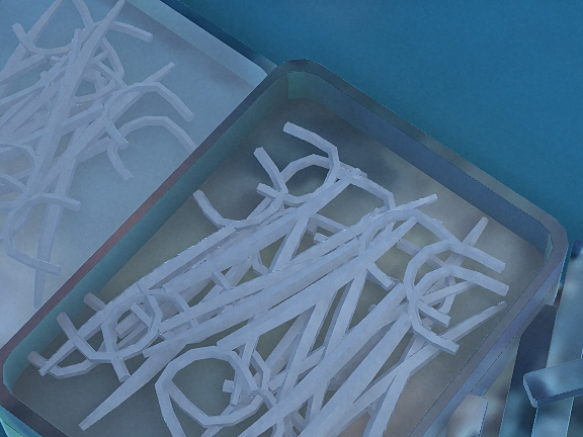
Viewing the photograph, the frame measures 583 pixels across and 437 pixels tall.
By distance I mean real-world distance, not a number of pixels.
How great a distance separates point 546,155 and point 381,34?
0.047 metres

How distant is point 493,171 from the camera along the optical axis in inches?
12.73

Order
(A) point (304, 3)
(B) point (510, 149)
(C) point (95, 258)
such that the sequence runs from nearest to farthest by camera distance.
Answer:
(C) point (95, 258)
(B) point (510, 149)
(A) point (304, 3)

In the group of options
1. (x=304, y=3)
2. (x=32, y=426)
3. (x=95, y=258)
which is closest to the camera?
(x=32, y=426)

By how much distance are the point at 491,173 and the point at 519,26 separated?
45mm

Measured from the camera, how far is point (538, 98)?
0.299 m

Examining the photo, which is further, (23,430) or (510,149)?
(510,149)

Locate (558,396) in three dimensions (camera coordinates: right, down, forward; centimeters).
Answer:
(5.2, 3.5, 27.8)

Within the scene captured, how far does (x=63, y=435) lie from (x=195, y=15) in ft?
0.403

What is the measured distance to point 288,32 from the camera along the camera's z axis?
0.346m

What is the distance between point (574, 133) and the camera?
0.297m

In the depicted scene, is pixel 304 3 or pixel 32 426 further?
pixel 304 3

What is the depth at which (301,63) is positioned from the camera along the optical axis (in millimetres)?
318

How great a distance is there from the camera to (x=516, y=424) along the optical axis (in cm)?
28.3

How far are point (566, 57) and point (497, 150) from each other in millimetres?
37

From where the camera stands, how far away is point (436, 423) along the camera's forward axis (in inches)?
10.74

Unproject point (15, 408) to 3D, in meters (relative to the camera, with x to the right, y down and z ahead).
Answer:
(-0.053, 0.036, 0.274)

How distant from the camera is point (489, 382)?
29.4 centimetres

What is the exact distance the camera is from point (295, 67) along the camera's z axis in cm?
31.8

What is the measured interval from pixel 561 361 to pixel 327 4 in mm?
100

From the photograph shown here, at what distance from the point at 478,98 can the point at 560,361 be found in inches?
2.45

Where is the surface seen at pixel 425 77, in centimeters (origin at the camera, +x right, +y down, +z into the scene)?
(3.0, -3.2, 32.0)

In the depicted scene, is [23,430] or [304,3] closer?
[23,430]
